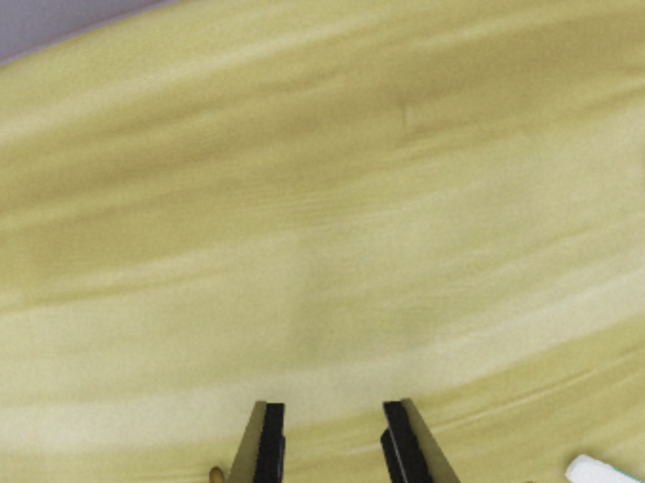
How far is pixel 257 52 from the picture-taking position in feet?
0.68

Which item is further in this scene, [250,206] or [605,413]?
[605,413]

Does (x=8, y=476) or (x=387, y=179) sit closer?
(x=387, y=179)

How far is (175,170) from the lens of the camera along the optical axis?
0.699ft

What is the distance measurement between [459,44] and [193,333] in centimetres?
18.7

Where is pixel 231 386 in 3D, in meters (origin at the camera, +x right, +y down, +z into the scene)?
(-0.044, 0.072, 0.228)

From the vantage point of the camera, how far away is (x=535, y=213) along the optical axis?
0.718 ft

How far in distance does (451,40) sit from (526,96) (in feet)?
0.15

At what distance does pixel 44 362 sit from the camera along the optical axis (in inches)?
8.89

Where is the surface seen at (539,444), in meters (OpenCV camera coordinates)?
(0.120, 0.117, 0.237)

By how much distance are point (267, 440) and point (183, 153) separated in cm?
13.0

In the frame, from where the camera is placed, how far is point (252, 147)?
212 millimetres

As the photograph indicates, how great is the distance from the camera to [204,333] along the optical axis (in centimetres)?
22.4

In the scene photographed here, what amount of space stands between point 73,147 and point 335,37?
0.14 metres

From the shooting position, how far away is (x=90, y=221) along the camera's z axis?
0.708 ft

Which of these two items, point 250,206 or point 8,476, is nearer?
point 250,206

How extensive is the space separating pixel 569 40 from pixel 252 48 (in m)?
0.16

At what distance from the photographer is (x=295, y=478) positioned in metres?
0.24

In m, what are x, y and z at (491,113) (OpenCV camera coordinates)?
(0.081, -0.059, 0.212)

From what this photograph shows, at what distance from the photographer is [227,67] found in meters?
0.21

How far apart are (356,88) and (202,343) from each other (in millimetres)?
140
